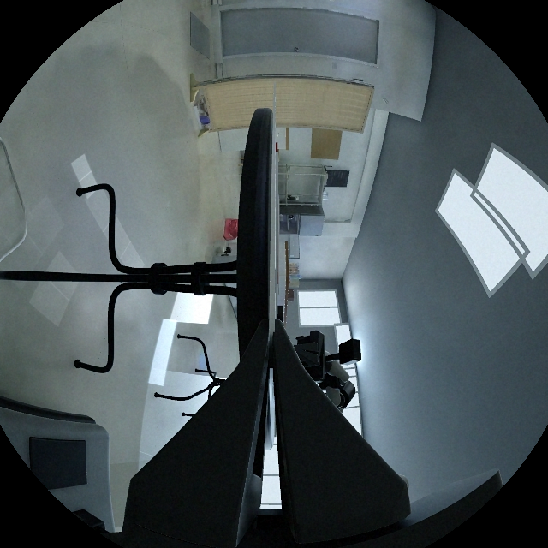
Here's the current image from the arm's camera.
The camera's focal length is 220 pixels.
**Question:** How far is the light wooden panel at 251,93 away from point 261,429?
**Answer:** That's roughly 200.0 cm.

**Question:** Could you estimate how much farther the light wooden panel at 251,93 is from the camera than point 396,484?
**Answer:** 131.2 cm farther.

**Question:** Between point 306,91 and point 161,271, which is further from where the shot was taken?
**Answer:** Point 306,91, it's more distant.

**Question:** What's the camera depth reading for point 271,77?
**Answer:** 120.4 cm.

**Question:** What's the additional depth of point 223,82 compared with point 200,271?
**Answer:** Roughly 73.8 cm farther from the camera.

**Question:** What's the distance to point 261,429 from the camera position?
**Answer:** 6.4 cm or so.

